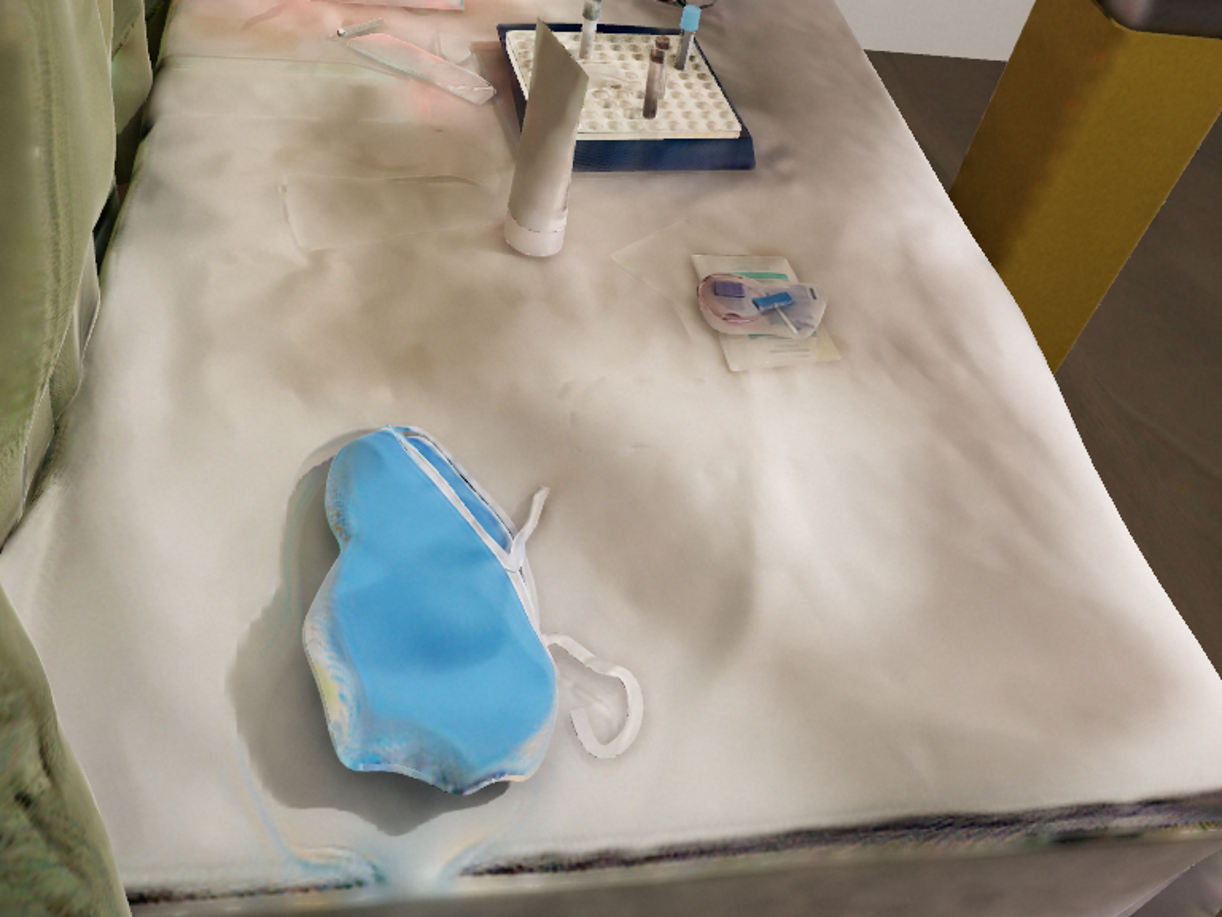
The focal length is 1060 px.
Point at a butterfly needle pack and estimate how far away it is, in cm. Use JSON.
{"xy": [774, 314], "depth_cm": 72.4}
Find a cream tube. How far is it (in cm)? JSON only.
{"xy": [559, 88], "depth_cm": 66.3}
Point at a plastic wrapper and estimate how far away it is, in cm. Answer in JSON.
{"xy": [398, 59], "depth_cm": 87.5}
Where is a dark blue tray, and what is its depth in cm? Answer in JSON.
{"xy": [704, 156], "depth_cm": 84.1}
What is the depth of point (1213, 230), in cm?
223.0
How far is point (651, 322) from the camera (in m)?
0.71
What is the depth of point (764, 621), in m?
0.56
